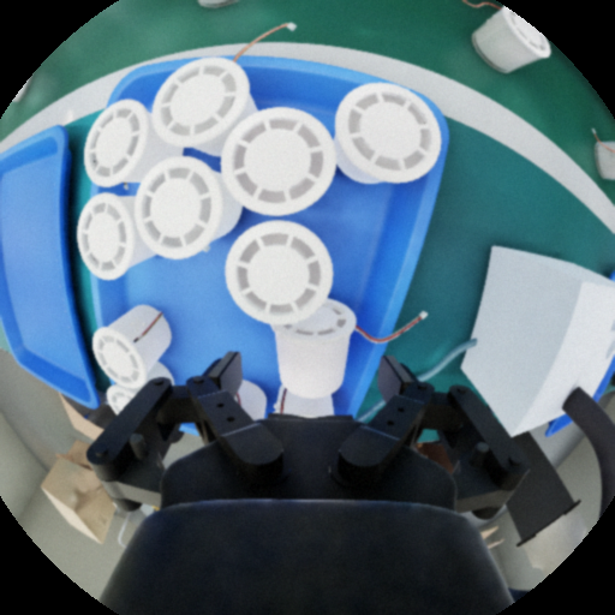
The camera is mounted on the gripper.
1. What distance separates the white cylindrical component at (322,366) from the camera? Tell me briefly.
15.3 cm.
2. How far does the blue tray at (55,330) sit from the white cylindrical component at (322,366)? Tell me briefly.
Estimated: 34.5 cm.
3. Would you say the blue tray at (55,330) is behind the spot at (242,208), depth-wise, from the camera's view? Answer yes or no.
Yes.
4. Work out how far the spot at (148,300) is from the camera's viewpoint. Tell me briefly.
About 19.2 cm from the camera.
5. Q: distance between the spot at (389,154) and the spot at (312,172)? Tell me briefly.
About 4.1 cm.
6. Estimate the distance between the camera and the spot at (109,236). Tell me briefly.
Somewhere near 11.5 cm.
